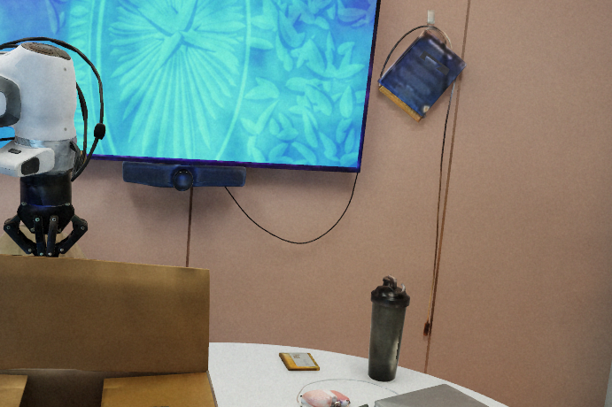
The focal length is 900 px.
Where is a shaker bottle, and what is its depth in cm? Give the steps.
Location: (390, 315)
Endpoints: (386, 382), (391, 274)
Size in the image = √((391 - 386)² + (382 - 274)²) = 108 px
Physical size ≈ 25.7 cm
Distance = focal length × physical size / size in the image = 900 × 25.7 / 108 = 214.2 cm
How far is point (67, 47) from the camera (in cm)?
135.4
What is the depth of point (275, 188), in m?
3.026
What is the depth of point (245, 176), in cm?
289.0
